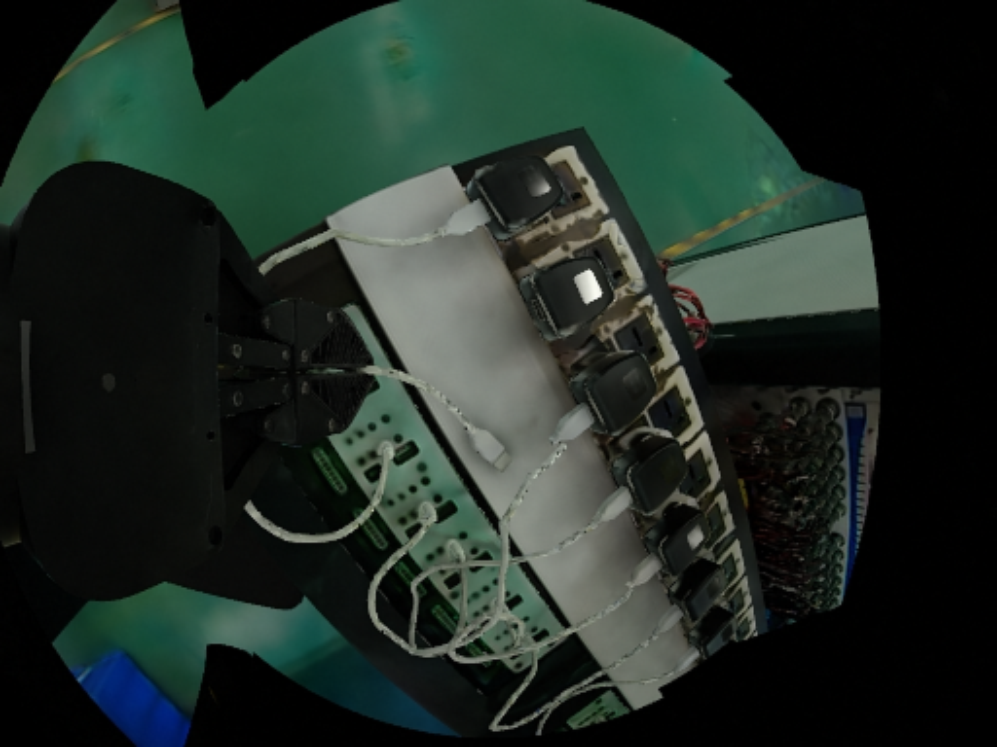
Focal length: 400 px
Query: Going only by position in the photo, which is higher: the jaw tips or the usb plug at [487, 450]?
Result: the jaw tips
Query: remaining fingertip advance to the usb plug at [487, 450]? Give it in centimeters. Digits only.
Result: 7.1
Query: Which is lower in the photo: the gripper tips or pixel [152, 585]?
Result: pixel [152, 585]
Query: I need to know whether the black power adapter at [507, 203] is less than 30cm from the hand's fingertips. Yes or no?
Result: yes
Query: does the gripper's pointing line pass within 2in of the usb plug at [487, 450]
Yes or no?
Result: no
